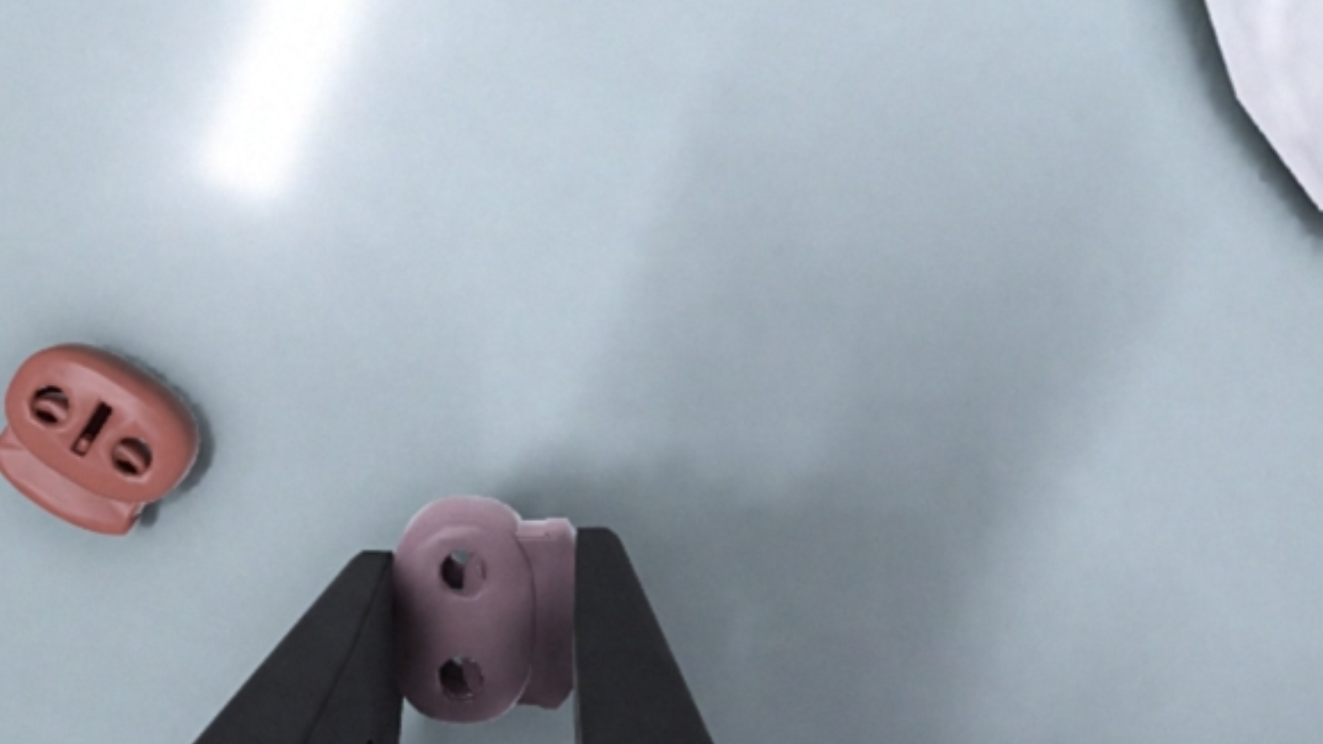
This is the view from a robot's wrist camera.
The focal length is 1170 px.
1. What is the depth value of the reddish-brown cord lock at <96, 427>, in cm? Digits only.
12.3
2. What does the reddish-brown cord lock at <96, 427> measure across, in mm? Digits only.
19
